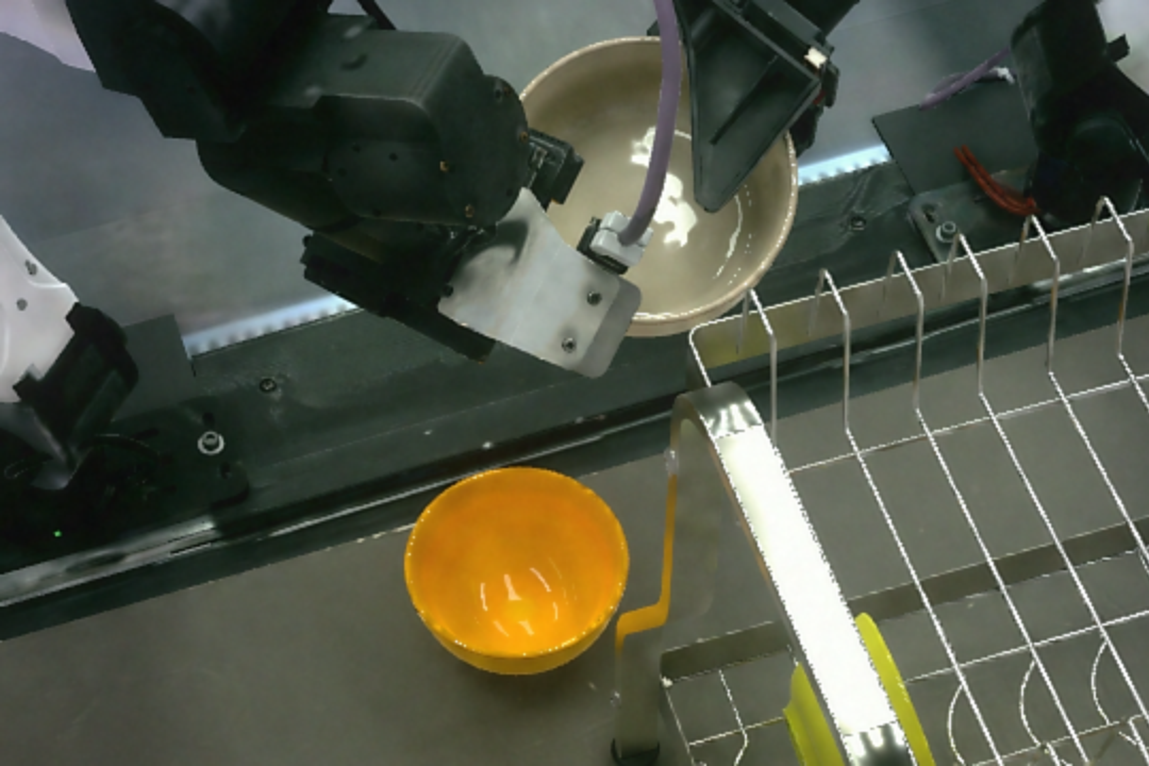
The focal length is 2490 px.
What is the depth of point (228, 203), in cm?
145.4
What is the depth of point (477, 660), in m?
1.228
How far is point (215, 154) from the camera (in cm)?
95.2
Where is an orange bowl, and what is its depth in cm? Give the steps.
Location: (509, 571)
Endpoints: (440, 644), (593, 491)
Size in the image = sqrt((593 - 440)^2 + (644 - 491)^2) = 216 px
Physical size: about 11.5 cm
Depth = focal length * physical size / size in the image = 2490 * 11.5 / 216 = 132.6 cm
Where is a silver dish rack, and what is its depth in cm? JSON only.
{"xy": [820, 633], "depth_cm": 81.7}
